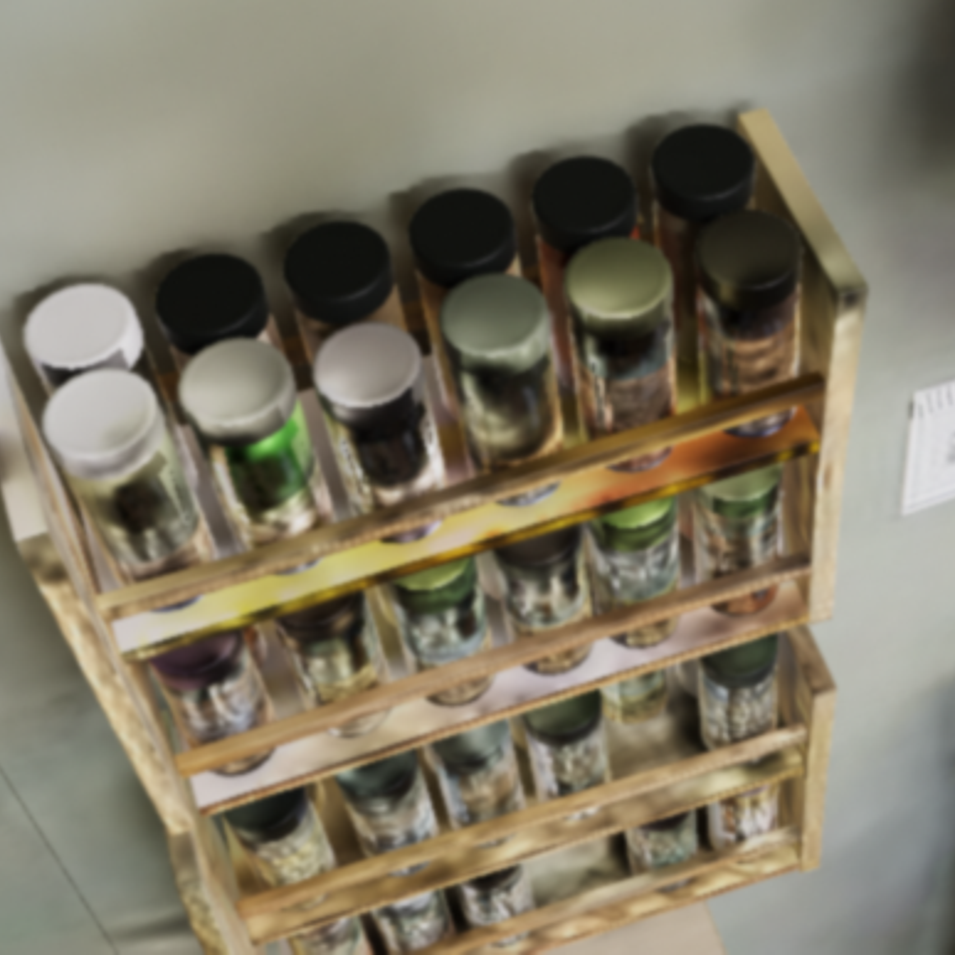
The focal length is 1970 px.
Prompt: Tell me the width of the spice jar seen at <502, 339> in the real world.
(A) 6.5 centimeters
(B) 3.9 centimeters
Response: (B)

